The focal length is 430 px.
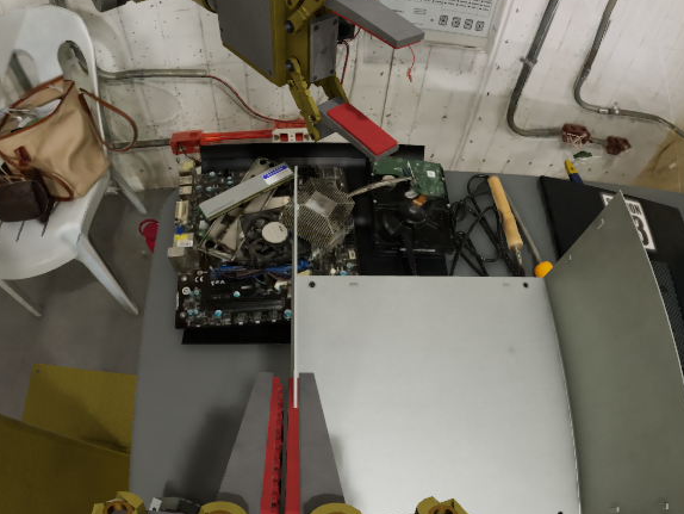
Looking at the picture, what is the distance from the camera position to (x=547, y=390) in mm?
207

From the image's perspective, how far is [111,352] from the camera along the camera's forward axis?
113.3 centimetres

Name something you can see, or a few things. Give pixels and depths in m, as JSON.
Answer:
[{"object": "beige handbag", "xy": [8, 150], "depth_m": 0.787}, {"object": "black power cord", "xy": [485, 189], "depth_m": 0.581}, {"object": "plastic chair", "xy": [0, 39], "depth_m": 0.755}]

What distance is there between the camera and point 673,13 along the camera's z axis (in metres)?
0.92

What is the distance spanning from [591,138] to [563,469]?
5.061 ft

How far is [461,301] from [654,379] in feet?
0.37

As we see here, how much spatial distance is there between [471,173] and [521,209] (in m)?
0.09

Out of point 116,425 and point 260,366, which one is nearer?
point 260,366

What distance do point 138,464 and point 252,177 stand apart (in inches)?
15.04

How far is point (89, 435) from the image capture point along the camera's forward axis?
75.4 centimetres

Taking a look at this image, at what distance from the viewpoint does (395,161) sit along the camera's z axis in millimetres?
572

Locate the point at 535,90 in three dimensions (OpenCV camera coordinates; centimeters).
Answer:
(62.6, -53.5, 122.4)

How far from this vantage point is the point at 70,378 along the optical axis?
81.1 cm

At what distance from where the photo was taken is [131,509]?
63mm

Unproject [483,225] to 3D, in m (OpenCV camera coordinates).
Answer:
(0.190, -0.043, 0.558)

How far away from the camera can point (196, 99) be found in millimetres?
1153

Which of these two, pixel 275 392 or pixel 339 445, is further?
pixel 339 445

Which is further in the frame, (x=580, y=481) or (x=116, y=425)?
(x=116, y=425)
